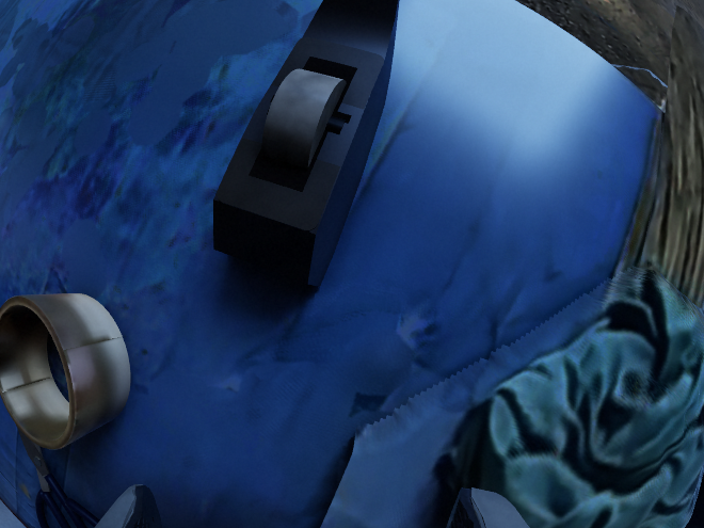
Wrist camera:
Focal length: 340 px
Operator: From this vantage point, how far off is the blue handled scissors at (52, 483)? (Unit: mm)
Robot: 146 millimetres from the camera.
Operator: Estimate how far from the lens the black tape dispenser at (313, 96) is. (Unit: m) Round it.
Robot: Its depth is about 0.11 metres.
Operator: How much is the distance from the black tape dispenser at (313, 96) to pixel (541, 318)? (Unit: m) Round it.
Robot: Roughly 0.16 metres.
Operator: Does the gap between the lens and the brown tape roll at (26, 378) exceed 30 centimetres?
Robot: Nope.
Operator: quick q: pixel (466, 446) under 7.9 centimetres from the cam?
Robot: Nope.
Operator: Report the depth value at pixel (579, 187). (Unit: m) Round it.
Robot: That's 0.17 metres.
